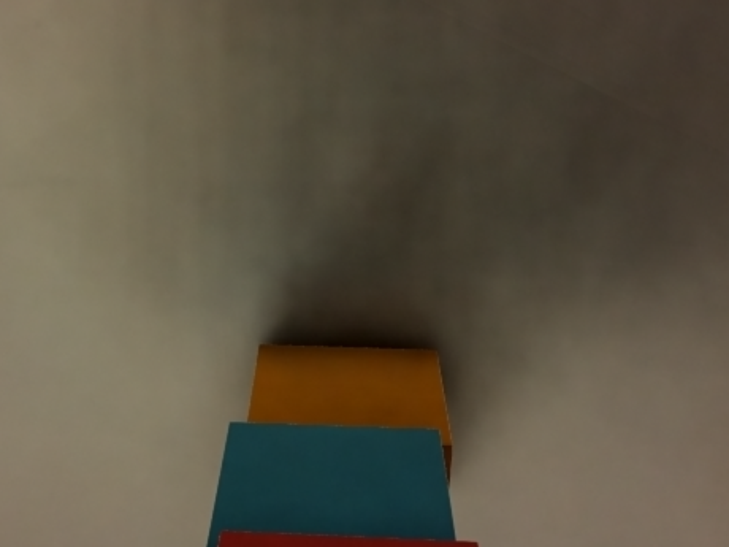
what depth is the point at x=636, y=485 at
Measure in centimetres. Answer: 26.6
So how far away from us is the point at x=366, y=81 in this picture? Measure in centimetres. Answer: 22.7
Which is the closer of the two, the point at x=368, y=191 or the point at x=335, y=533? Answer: point at x=335, y=533
